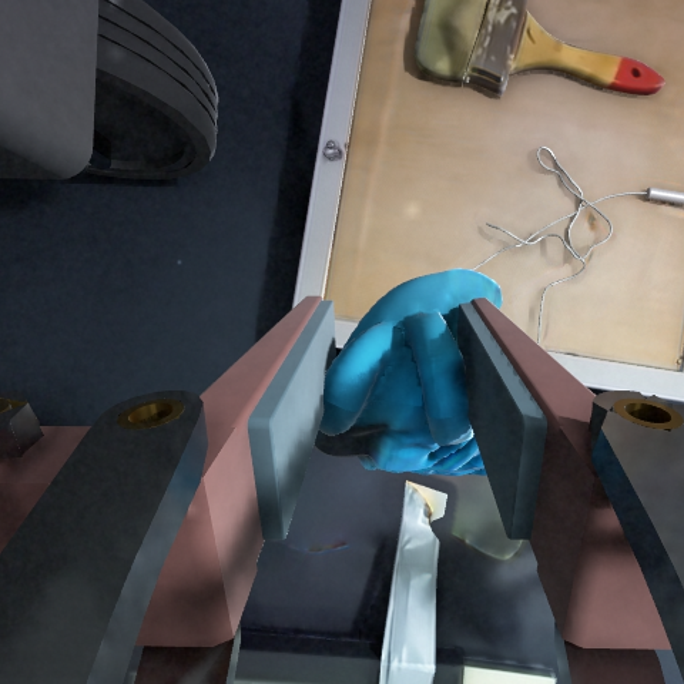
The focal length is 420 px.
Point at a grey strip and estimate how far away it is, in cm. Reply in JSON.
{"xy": [412, 627], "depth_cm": 31.9}
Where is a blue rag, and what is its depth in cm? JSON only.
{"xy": [401, 384], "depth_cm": 10.2}
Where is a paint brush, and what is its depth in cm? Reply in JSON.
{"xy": [448, 57], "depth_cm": 29.3}
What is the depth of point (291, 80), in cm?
35.0
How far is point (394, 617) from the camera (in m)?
0.321
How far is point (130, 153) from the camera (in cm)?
30.0
